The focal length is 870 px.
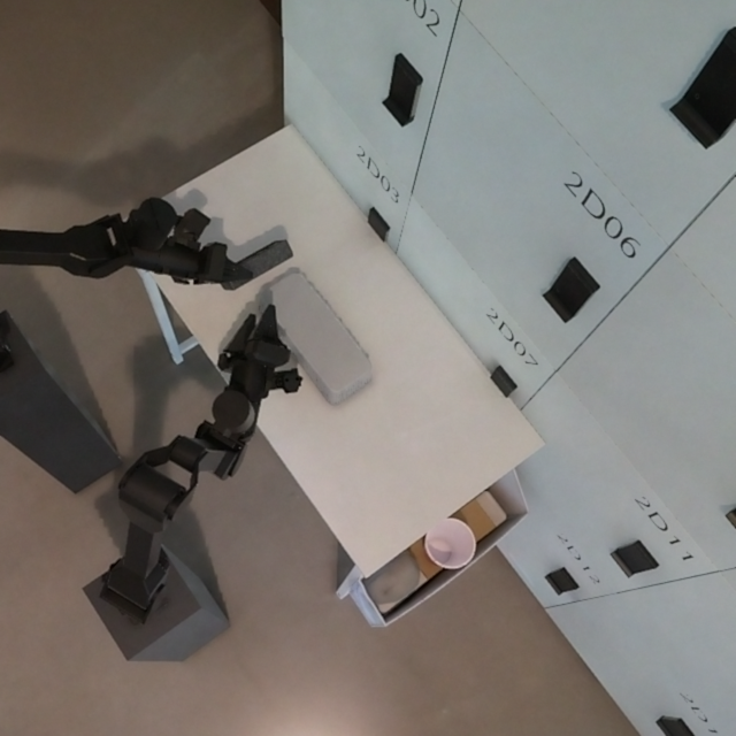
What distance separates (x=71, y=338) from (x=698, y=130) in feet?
6.221

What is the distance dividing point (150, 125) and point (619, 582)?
1.834 metres

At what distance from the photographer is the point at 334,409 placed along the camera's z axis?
5.077ft

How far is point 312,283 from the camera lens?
5.323ft

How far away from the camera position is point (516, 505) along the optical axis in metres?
1.793

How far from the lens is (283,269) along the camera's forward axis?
64.04 inches

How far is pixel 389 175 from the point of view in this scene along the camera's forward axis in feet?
4.881

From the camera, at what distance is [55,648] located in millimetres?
2087

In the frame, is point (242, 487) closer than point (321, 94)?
No

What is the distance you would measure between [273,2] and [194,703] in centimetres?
201.3

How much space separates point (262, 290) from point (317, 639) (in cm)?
97.7

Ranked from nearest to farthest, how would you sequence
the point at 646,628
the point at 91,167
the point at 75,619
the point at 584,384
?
the point at 584,384, the point at 646,628, the point at 75,619, the point at 91,167

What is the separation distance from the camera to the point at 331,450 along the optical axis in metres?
1.523

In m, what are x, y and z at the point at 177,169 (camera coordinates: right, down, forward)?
(-0.555, -0.578, 2.530)

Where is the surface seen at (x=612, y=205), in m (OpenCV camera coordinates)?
(0.283, -0.189, 1.006)

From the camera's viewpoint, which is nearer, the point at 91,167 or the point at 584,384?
the point at 584,384

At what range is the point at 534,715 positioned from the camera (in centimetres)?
212.9
